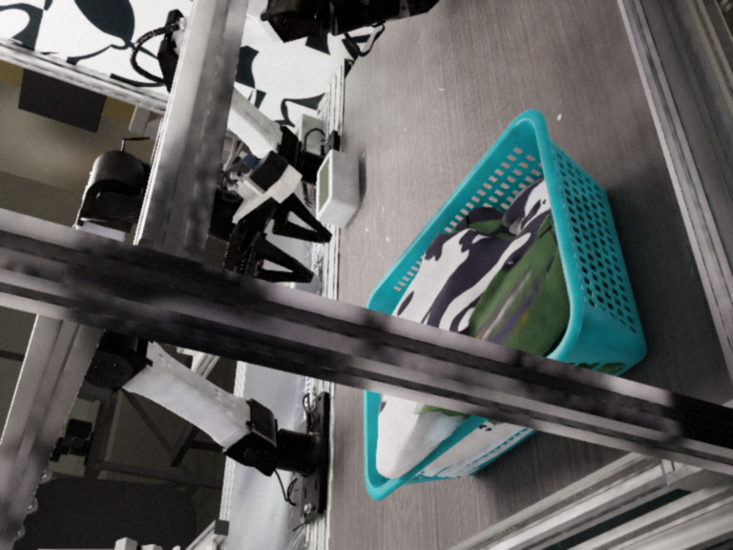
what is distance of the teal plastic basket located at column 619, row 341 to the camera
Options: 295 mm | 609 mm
609 mm
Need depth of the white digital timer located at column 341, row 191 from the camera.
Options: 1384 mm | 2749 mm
1384 mm
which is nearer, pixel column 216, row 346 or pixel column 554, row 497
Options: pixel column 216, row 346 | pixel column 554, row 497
pixel column 216, row 346
